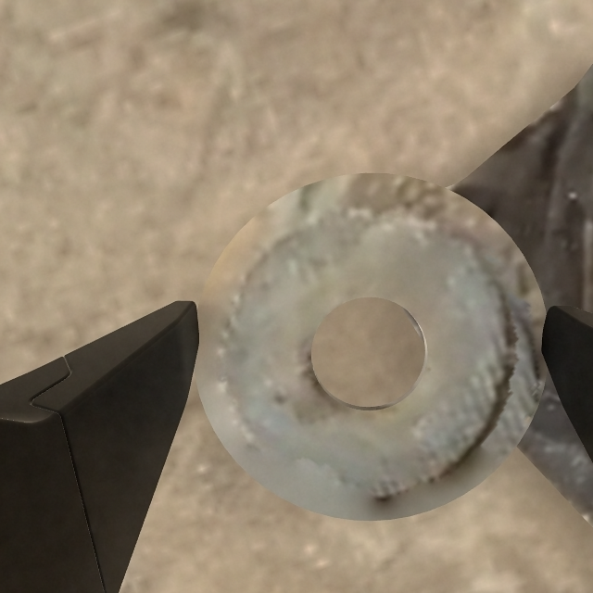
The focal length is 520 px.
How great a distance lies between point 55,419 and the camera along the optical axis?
6.0cm

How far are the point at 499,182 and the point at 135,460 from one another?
118 millimetres

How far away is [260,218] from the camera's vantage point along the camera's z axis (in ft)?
0.360

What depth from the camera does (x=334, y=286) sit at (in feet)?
0.363

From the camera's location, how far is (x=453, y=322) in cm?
11.1

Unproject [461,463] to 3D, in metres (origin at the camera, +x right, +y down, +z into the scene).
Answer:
(0.037, 0.037, 0.115)

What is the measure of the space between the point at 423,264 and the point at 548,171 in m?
0.063

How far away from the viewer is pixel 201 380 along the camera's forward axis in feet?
0.376

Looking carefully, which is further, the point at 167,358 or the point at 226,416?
the point at 226,416

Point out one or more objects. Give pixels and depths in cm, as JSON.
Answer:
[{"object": "grey worn disc", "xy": [248, 406], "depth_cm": 11.5}]

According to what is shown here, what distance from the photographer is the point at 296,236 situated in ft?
0.361

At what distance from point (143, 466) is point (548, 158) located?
130 mm

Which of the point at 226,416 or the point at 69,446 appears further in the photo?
the point at 226,416

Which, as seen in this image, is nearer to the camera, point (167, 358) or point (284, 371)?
point (167, 358)

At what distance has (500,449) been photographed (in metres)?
0.114

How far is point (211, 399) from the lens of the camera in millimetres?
115

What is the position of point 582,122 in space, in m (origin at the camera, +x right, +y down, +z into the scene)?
(0.079, -0.048, 0.143)

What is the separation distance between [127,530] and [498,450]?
3.08 inches
